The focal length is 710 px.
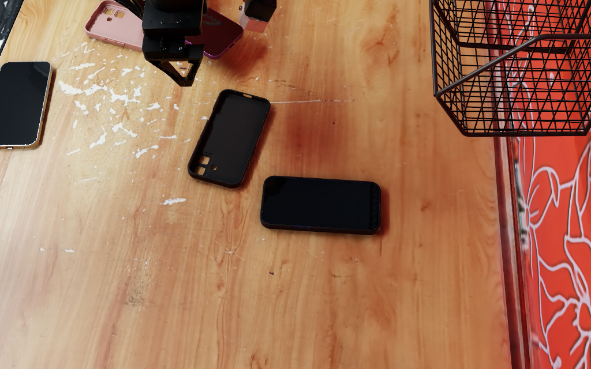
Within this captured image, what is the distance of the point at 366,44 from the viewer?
3.483 ft

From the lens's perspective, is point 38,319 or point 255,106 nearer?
point 38,319

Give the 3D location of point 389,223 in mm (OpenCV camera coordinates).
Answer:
(119, 50, 893)

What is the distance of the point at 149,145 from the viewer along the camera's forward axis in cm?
95.2

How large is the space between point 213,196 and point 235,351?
209 mm

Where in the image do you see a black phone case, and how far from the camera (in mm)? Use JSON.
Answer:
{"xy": [236, 142], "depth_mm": 954}

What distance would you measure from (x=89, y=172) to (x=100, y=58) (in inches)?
7.90

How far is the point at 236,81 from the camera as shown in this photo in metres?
1.02

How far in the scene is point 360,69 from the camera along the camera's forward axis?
103.4 cm

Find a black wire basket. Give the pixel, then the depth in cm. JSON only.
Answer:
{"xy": [512, 51], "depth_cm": 54.9}

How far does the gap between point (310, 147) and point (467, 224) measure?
228mm

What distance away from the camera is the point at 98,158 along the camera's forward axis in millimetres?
938

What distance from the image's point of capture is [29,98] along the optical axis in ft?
3.20

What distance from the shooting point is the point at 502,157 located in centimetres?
97.2

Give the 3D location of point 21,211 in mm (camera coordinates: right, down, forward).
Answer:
(-344, 34, 890)

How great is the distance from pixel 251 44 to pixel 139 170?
0.879 ft

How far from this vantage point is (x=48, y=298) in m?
0.83

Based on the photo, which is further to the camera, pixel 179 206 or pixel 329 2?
pixel 329 2

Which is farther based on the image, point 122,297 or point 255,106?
point 255,106
